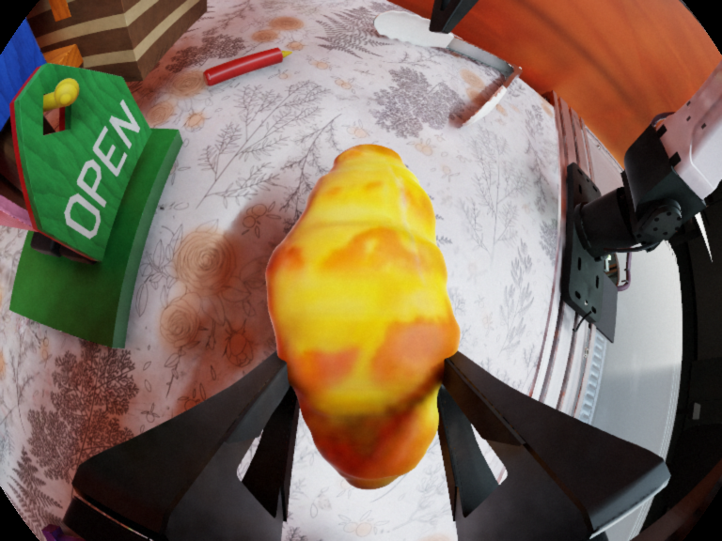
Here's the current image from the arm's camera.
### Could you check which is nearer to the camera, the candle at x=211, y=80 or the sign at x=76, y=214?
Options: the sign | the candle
the sign

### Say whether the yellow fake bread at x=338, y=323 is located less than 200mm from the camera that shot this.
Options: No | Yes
Yes

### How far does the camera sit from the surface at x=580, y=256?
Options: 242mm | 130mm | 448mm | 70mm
242mm

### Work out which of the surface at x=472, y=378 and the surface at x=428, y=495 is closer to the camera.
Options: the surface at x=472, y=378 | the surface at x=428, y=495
the surface at x=472, y=378

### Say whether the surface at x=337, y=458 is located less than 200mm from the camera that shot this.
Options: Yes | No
Yes

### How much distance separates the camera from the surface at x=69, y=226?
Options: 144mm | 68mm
68mm

